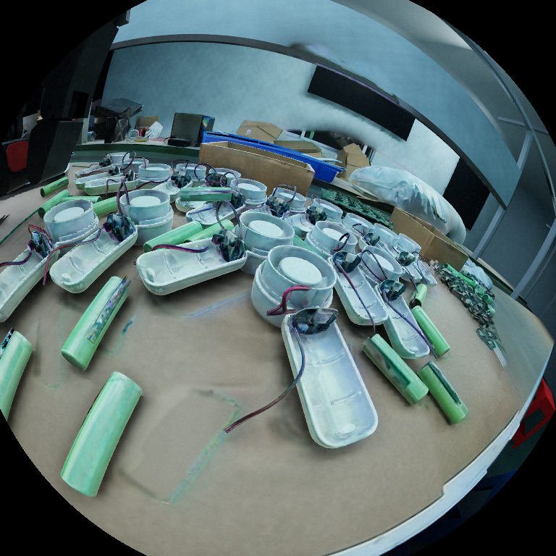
(1) Find the depth of the fan @ (284, 303).
Solution: 85 mm
(2) Could you work out the distance between the fan @ (284, 303) and the spot at pixel (300, 40)?
Solution: 868 mm
(3) Tell which is farther away: the green battery @ (107, 415) or the spot at pixel (355, 334).
Solution: the spot at pixel (355, 334)
(4) Tell me which of the spot at pixel (173, 139) and the spot at pixel (116, 337) is more distant from the lens.
Solution: the spot at pixel (173, 139)
